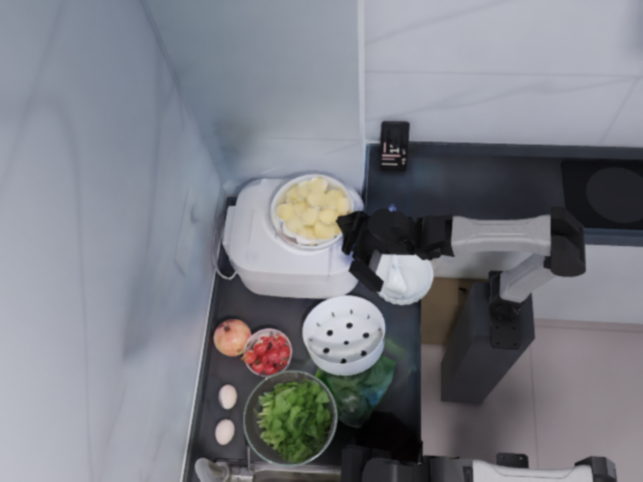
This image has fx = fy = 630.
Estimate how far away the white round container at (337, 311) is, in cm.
151.4
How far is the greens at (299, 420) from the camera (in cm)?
142.4
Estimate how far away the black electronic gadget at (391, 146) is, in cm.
168.0
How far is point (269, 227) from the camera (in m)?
1.464
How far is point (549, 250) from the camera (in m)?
1.153
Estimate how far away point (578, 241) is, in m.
1.183
